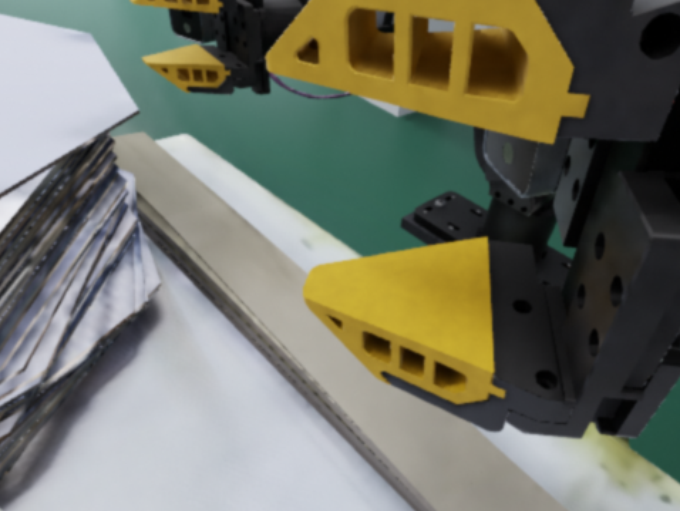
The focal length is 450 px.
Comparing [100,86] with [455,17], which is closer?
[455,17]

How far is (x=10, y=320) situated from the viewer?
0.729 feet

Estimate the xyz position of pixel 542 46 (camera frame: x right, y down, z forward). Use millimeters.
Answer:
(30, -31, 62)

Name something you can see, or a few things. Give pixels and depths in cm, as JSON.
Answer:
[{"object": "cardboard strip", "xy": [286, 367], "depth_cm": 29.6}]

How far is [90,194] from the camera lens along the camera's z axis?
0.964ft

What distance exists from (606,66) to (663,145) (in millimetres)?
38

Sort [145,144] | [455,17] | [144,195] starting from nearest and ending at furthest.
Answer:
[455,17]
[144,195]
[145,144]

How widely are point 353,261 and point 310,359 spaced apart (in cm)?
15.5

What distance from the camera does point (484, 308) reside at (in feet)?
0.408

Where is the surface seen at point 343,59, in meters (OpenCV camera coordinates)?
(0.001, -0.036, 0.084)

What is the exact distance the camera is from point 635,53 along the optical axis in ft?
0.189

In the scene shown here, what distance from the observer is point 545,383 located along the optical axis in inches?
4.29

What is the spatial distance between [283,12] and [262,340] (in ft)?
1.019

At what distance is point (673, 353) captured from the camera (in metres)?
0.089

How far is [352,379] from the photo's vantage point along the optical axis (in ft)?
0.902

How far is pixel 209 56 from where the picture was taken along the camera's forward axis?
0.442m

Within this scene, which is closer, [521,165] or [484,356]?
[484,356]

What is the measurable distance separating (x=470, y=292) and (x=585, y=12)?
8.6 centimetres
